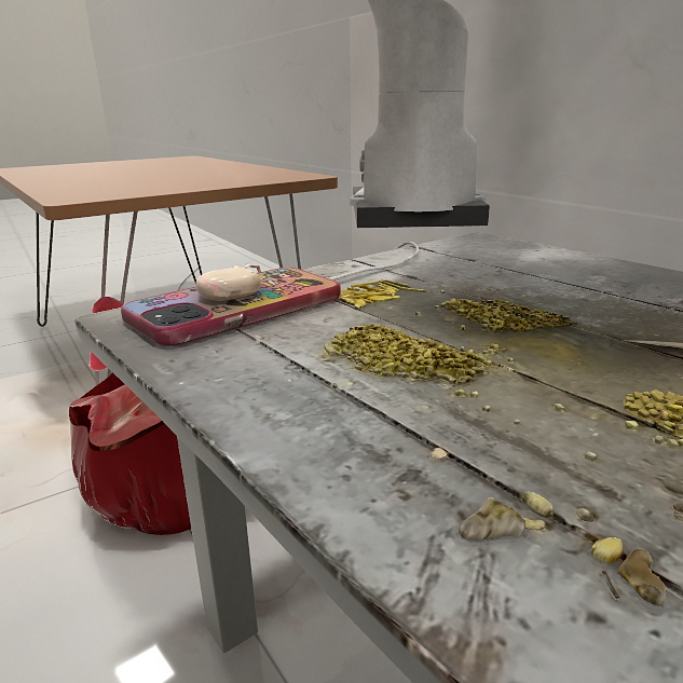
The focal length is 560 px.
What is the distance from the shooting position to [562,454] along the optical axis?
247 millimetres

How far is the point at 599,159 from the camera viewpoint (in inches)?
30.38

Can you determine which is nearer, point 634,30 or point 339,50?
point 634,30

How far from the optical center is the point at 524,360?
13.27 inches

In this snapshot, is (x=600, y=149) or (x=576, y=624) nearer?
(x=576, y=624)

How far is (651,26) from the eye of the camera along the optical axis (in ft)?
2.225

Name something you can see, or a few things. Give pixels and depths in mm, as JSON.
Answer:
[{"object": "brown food scrap", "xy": [638, 574], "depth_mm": 180}, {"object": "white earbud case", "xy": [208, 285], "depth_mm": 401}, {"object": "smartphone", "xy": [167, 310], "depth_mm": 393}]

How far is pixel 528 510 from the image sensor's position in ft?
0.699

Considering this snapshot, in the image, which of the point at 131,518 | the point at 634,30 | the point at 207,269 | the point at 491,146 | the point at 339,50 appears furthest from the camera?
the point at 207,269

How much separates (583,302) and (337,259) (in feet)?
3.356

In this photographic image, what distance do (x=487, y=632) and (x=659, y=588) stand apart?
0.192 ft

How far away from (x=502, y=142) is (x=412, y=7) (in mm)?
331

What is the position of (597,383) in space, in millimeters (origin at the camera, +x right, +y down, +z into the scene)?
(142, 23, 308)

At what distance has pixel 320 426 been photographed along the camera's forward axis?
0.891ft

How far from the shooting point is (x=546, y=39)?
31.42 inches

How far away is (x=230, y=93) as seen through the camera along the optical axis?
173.4 cm

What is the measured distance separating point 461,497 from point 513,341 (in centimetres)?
17.0

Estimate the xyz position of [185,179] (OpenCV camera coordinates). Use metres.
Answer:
(-0.261, -0.270, 0.927)
